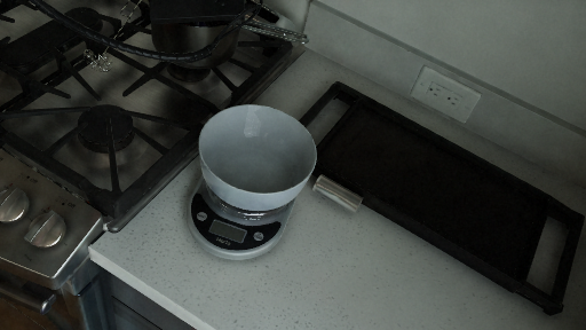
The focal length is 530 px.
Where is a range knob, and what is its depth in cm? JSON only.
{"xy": [44, 225], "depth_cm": 71.0}
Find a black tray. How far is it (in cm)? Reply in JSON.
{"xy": [448, 207], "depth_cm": 90.2}
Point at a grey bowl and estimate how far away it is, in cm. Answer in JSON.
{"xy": [238, 170], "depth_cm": 83.7}
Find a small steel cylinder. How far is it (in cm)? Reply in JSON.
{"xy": [353, 205], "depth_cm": 86.0}
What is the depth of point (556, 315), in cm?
82.6
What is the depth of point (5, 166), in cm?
78.0
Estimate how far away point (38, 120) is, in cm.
92.3
